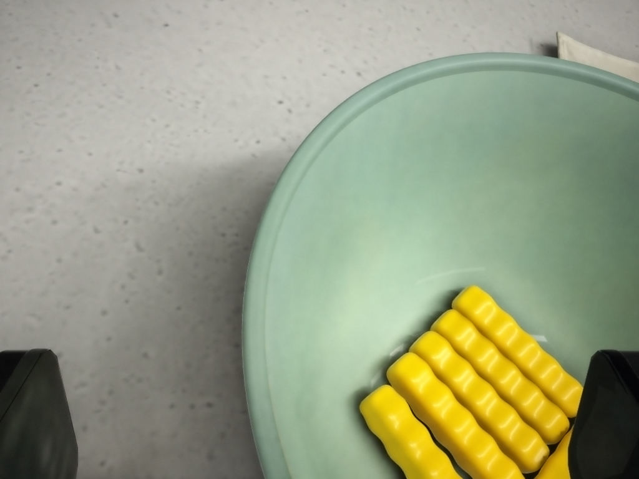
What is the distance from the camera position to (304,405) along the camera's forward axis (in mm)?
167

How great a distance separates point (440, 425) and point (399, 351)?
2.8cm

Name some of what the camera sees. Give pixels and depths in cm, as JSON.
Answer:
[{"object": "yellow toy fries", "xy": [555, 386], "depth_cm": 19.8}]

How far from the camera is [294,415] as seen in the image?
0.156m

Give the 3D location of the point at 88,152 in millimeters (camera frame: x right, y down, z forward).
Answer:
(-84, -32, 224)

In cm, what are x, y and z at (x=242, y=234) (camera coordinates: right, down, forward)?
(-2.8, -0.2, 22.3)

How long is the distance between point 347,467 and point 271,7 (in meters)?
0.206

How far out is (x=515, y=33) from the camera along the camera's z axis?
317 mm

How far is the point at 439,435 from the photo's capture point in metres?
0.189

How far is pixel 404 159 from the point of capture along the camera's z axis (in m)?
0.179

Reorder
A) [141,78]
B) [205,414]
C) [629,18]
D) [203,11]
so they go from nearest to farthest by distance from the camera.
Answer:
[205,414] < [141,78] < [203,11] < [629,18]

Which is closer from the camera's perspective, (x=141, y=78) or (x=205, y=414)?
(x=205, y=414)

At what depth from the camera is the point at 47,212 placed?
0.209m

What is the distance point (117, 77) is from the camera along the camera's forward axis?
0.244 meters

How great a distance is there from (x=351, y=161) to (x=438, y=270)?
0.227ft

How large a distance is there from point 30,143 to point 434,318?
15.6cm

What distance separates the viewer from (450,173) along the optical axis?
19.3 centimetres

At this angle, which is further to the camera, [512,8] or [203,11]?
[512,8]
